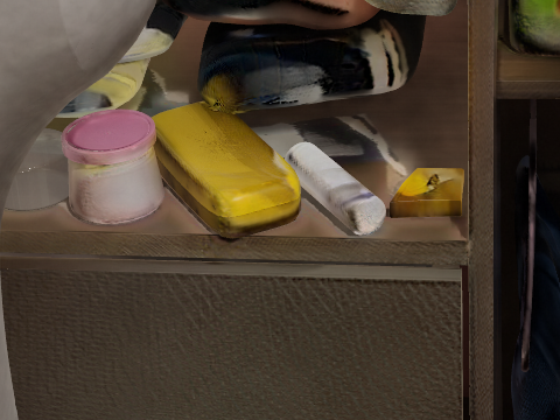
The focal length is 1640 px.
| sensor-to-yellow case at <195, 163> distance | 1169 millimeters. |
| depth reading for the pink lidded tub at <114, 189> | 1155 millimeters. |
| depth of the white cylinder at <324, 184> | 1154 millimeters. |
